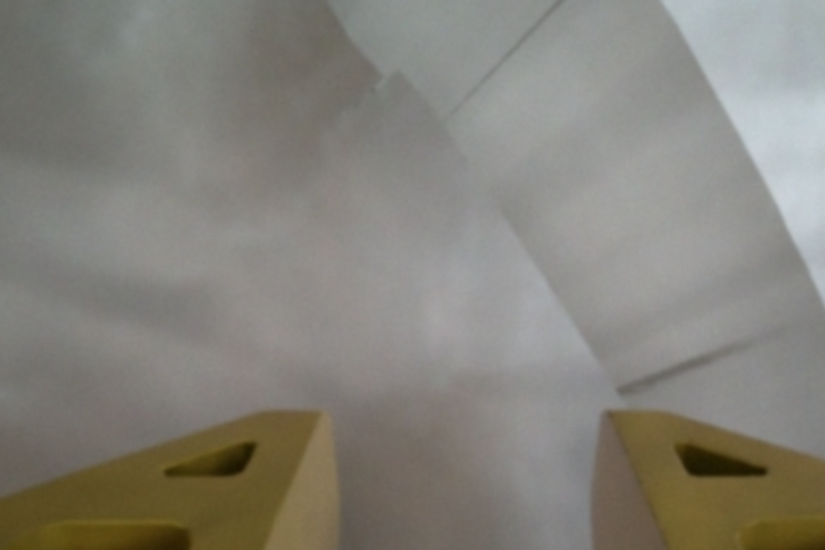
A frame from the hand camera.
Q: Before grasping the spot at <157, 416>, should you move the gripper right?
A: no
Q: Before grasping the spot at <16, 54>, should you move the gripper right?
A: no
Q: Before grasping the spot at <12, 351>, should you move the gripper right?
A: no
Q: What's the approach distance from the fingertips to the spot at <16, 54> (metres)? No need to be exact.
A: About 0.06 m.
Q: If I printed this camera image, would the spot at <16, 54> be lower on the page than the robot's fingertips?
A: No.
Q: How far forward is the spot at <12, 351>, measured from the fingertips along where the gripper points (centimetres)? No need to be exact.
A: 4 cm ahead.
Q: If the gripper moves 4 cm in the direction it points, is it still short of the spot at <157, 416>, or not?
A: no
